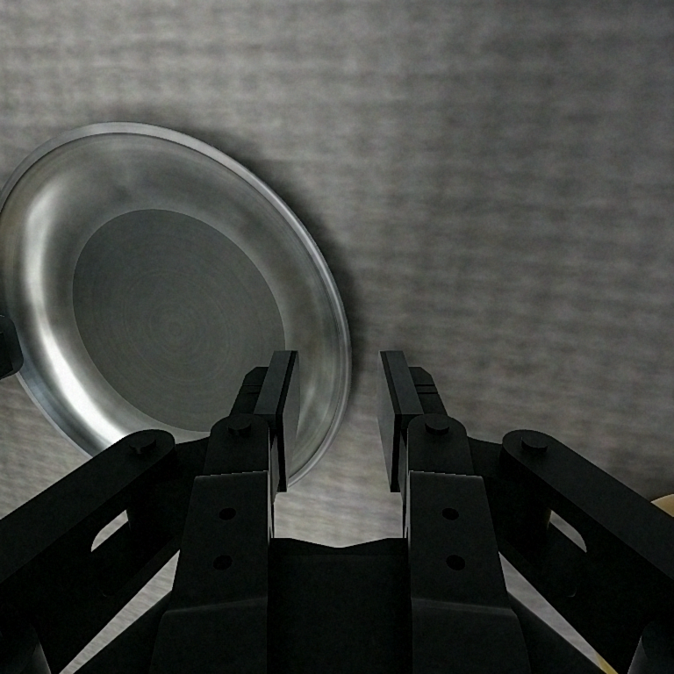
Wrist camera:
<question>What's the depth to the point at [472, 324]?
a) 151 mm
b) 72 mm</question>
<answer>a</answer>
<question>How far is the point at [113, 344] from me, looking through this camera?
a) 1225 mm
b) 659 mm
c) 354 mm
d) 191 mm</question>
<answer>d</answer>
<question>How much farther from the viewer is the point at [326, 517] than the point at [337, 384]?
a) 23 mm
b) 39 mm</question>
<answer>b</answer>
